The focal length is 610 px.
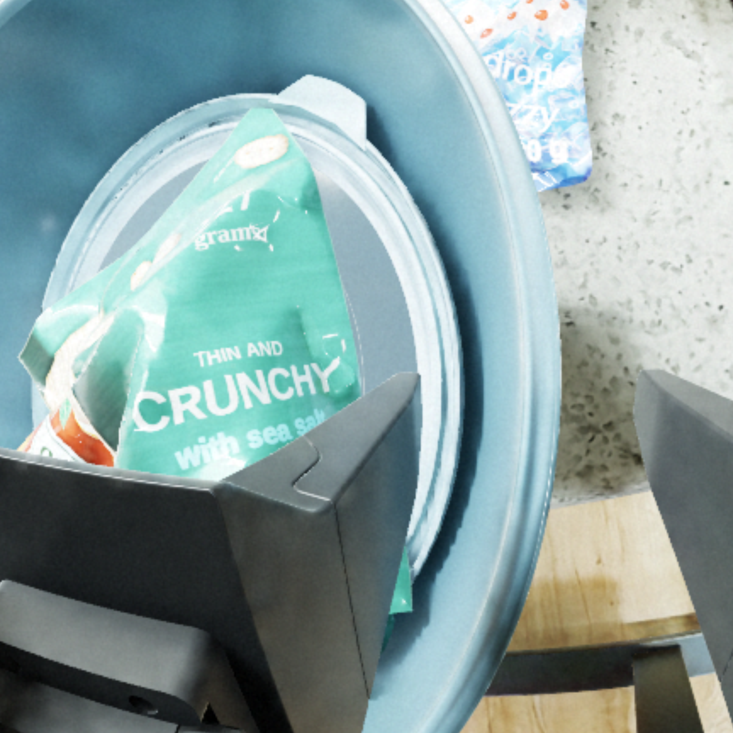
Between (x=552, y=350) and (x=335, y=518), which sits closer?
(x=335, y=518)

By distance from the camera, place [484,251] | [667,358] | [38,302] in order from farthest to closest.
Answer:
[38,302] > [667,358] > [484,251]

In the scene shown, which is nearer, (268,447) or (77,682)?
(77,682)

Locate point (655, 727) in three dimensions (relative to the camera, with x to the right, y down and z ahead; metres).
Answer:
(0.326, 0.463, 0.609)

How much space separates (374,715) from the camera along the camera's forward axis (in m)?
0.146

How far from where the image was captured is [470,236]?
16.4 centimetres

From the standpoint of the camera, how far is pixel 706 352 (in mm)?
199

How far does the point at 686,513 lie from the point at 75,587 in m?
0.080

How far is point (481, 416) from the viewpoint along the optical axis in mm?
169

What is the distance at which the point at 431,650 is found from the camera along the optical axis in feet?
0.467

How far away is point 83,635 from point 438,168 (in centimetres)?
15.5

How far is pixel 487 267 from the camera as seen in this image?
0.154 metres

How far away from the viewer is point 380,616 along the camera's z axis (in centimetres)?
8.3

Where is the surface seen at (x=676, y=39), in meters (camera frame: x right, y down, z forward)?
(0.129, -0.136, 0.207)

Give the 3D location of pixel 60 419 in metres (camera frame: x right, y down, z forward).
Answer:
(-0.118, 0.024, 0.217)

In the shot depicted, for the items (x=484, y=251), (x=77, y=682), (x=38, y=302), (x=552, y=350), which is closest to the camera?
(x=77, y=682)

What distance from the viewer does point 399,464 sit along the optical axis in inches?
3.52

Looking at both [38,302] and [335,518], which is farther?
[38,302]

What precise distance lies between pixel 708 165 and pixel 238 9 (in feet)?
0.620

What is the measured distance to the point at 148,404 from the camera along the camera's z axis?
0.496 ft

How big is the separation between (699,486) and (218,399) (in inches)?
4.65

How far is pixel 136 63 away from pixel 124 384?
0.143 m

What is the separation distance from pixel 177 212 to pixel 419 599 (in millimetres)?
161
